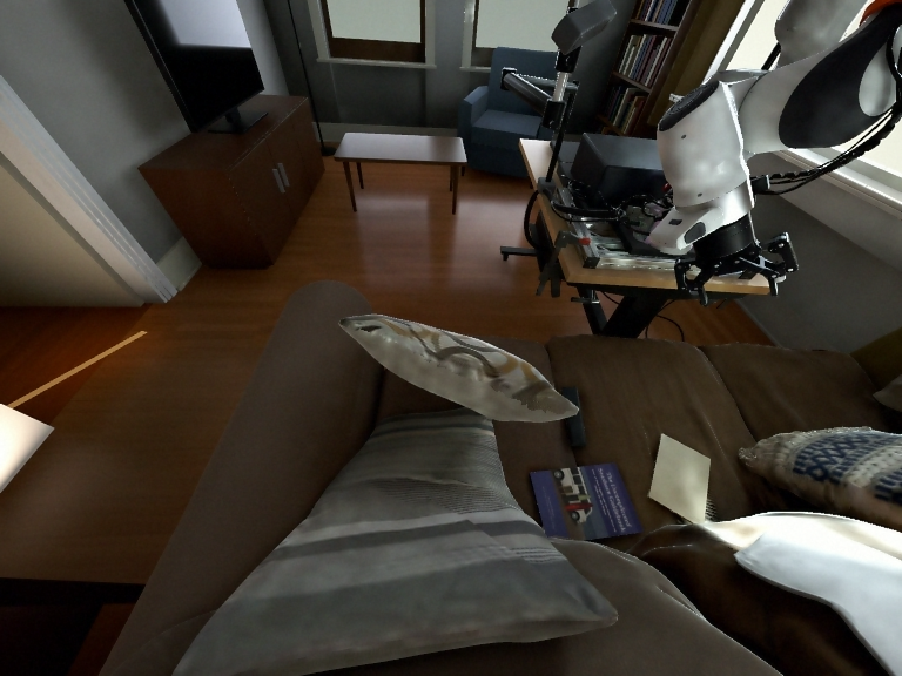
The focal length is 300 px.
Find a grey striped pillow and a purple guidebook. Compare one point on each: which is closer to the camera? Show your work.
Grey striped pillow: pixel (430, 538), depth ~ 38.4 cm
Purple guidebook: pixel (585, 499), depth ~ 72.4 cm
Compare the depths: 38.4 < 72.4
Closer: grey striped pillow
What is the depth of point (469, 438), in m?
0.708
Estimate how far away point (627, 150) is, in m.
1.034
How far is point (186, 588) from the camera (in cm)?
37.8
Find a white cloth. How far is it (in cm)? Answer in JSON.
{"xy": [843, 567], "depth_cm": 39.1}
